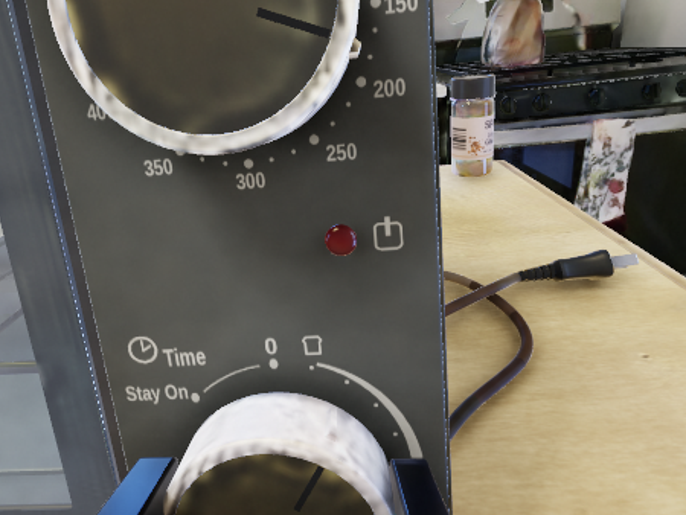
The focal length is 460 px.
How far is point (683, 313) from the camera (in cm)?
24.1
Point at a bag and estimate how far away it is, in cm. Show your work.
Pixel: (508, 38)
Endpoints: (488, 16), (542, 10)
Apparent size = √((542 − 488)² + (16 − 10)²) = 54 px
Physical size ≈ 14.9 cm
Distance from the camera = focal length × physical size ÷ apparent size = 460 × 14.9 ÷ 54 = 126.9 cm
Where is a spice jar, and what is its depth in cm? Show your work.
Pixel: (468, 143)
Endpoints: (472, 75), (472, 176)
Apparent size = 176 − 75 = 101 px
Physical size ≈ 10.4 cm
Distance from the camera = focal length × physical size ÷ apparent size = 460 × 10.4 ÷ 101 = 47.4 cm
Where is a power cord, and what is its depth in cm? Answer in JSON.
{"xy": [589, 267], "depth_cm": 26.4}
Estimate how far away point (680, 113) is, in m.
1.305
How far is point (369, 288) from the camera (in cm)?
8.6
